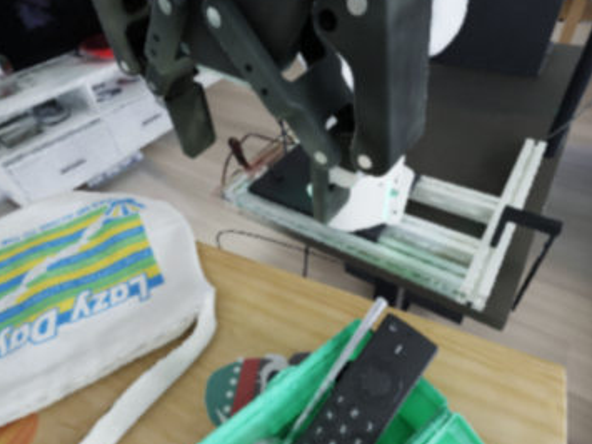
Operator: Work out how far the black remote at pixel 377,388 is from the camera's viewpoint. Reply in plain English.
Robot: Its depth is about 23.4 cm.
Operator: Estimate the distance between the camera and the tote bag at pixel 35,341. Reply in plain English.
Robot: I'd estimate 33.7 cm.
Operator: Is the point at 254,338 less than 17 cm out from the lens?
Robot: no
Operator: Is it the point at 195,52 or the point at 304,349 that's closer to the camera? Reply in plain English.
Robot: It looks like the point at 195,52 is nearer.
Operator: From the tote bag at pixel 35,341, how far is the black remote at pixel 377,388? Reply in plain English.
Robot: Straight line: 30.2 cm.
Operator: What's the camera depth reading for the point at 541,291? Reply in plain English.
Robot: The camera is 147.0 cm from the point at 541,291.
